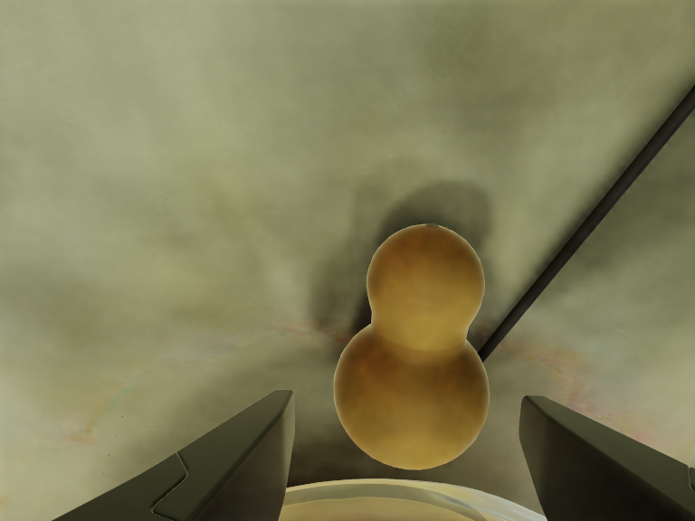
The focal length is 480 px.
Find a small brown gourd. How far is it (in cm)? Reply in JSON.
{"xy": [398, 371], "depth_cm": 9.4}
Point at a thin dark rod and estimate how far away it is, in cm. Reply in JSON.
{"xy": [681, 112], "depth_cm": 9.3}
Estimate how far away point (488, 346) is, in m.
0.12
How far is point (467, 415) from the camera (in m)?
0.09
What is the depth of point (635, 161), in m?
0.10
